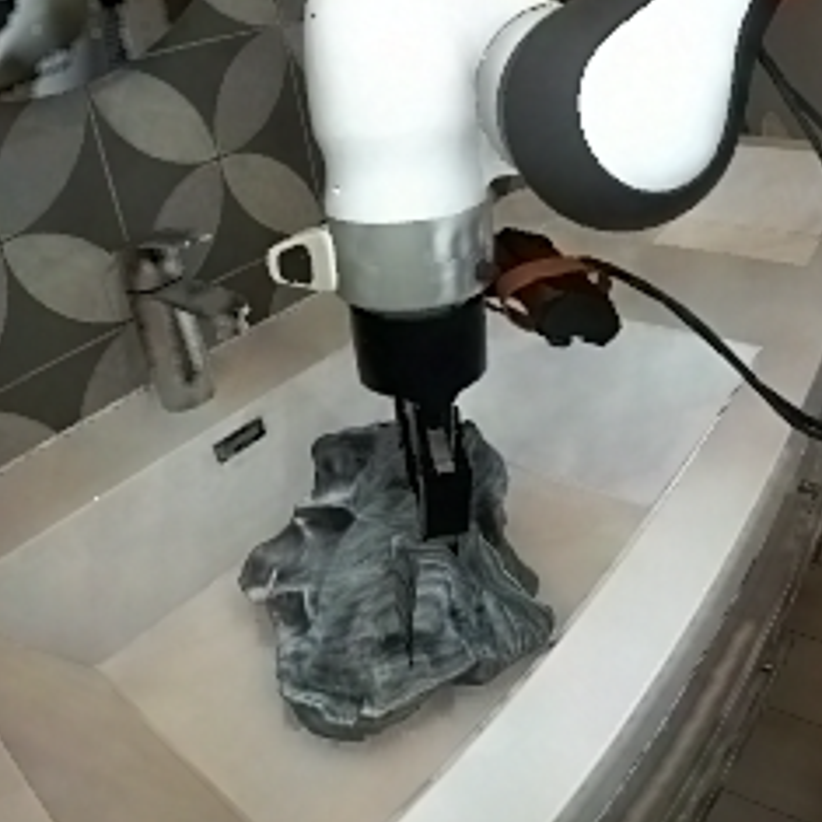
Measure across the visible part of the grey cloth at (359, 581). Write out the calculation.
True size ≈ 17.1 cm
Edge pixels: (269, 615), (503, 528)
Size in the image = √((503 - 269)² + (615 - 528)²) = 250 px
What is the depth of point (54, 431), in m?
0.58
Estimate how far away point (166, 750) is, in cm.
41.7
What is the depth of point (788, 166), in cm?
102.0
